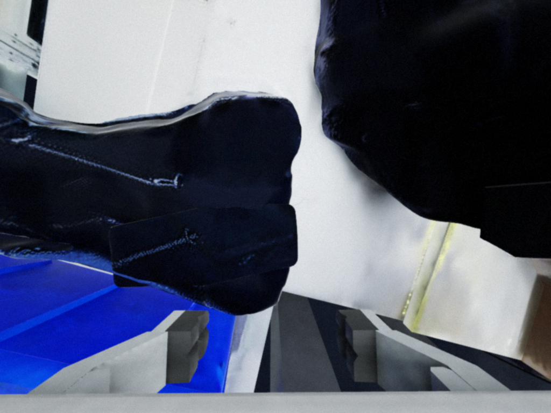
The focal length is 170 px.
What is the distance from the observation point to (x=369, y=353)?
62 millimetres

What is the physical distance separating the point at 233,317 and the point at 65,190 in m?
0.354

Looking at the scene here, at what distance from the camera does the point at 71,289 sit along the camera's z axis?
0.276 m

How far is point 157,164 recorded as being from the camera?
0.287 metres

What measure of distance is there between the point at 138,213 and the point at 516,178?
0.534 metres

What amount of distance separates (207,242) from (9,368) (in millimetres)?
197

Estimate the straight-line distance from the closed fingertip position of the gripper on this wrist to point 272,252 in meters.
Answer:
0.211

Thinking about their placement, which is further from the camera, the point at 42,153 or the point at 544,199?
the point at 42,153

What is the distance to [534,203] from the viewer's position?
0.184 metres

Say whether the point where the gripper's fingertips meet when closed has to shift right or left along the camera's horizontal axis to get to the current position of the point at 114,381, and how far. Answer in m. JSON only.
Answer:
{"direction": "left", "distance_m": 0.045}

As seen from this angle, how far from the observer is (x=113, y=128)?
12.29 inches

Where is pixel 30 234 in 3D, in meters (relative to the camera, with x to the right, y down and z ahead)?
(-0.383, 0.044, 0.267)

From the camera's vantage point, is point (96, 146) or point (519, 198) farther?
point (96, 146)

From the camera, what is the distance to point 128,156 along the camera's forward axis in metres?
0.281

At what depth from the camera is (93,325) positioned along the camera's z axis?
223 millimetres

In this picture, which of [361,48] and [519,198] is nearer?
[519,198]

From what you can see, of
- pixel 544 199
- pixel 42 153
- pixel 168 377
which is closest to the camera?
pixel 168 377

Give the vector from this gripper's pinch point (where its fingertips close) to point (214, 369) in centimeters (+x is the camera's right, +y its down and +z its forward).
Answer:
(-7.3, 14.3, 12.7)

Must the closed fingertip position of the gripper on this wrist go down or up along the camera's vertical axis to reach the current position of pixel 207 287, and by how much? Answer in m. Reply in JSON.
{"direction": "down", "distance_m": 0.087}

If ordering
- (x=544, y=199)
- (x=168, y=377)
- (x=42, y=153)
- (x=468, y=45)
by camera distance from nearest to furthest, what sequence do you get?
(x=168, y=377) < (x=544, y=199) < (x=468, y=45) < (x=42, y=153)

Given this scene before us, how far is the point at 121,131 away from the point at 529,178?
571 mm

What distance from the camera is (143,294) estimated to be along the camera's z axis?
0.311 meters

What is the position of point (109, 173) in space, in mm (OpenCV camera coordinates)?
(-286, -56, 294)

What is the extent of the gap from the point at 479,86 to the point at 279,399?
344mm

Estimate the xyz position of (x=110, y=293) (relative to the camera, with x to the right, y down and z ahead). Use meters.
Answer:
(-0.281, 0.148, 0.290)

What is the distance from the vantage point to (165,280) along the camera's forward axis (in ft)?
0.942

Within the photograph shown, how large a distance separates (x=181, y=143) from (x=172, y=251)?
0.591ft
